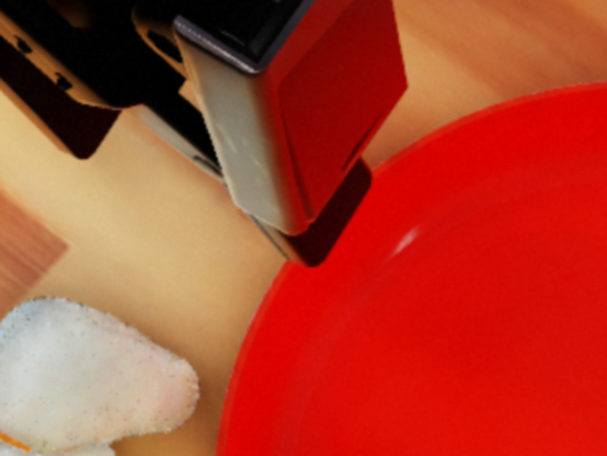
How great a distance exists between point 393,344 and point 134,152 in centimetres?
7.4

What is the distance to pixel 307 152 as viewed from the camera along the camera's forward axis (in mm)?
271

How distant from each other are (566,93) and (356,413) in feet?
0.27

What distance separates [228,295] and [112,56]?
14.5 cm

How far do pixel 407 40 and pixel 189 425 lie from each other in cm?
10.5

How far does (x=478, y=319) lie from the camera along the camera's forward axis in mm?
419

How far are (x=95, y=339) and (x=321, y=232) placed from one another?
6.3cm

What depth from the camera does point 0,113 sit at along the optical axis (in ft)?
1.45

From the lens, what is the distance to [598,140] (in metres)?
0.43

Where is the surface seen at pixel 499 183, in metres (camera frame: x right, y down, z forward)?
(0.043, -0.010, 0.429)

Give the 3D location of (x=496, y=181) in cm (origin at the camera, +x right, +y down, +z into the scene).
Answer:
(4.2, -1.0, 42.9)

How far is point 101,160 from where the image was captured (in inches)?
17.17

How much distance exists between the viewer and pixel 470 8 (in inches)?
17.84

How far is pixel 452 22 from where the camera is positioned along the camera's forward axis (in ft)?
1.48

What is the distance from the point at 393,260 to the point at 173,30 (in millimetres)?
186

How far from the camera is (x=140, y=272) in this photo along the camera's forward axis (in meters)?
0.42

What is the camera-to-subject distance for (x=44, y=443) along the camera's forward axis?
37.3cm

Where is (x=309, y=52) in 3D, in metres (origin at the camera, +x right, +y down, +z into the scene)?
(0.001, -0.023, 0.252)
